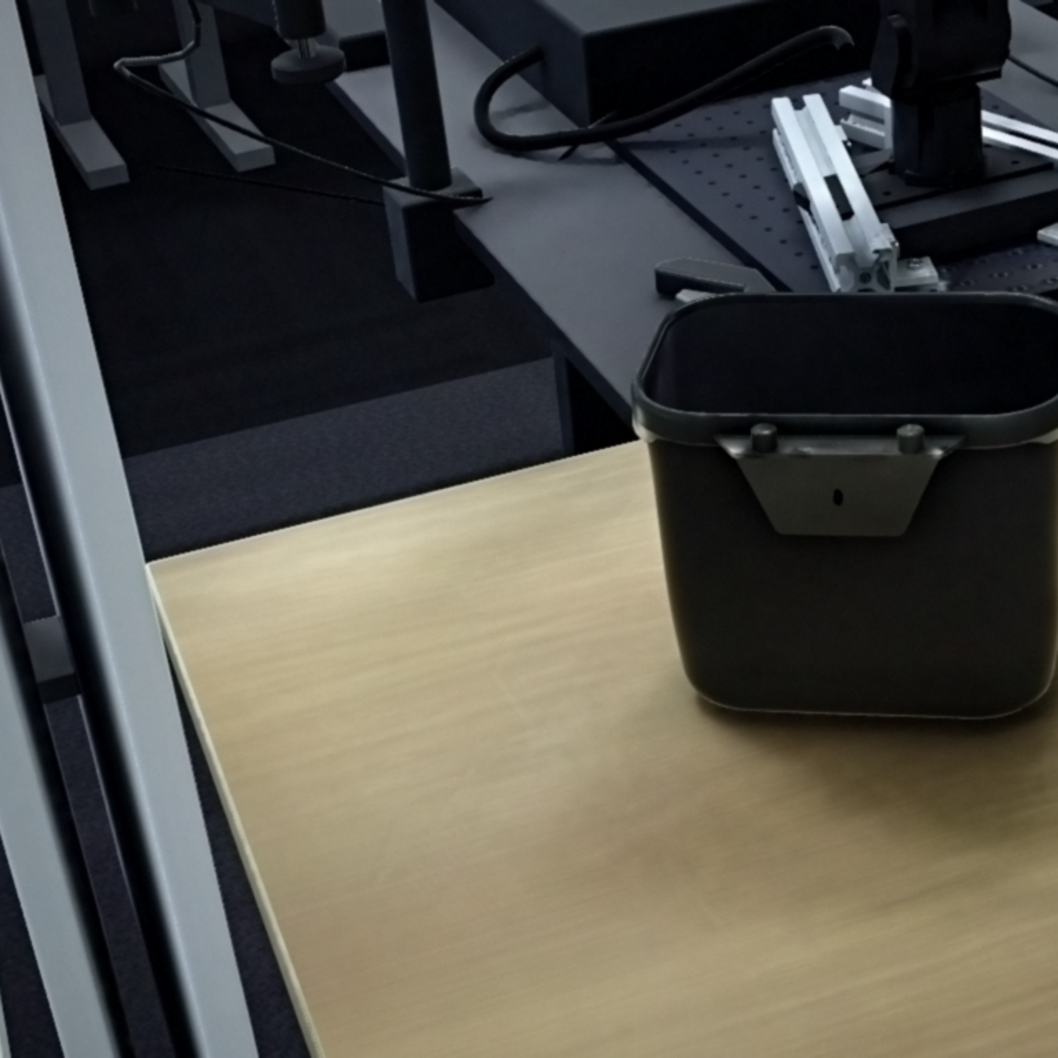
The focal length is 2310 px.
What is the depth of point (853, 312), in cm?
106.4
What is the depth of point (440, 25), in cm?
213.6
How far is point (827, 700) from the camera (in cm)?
104.3
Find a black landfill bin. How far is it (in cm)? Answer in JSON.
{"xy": [852, 515], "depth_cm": 96.0}
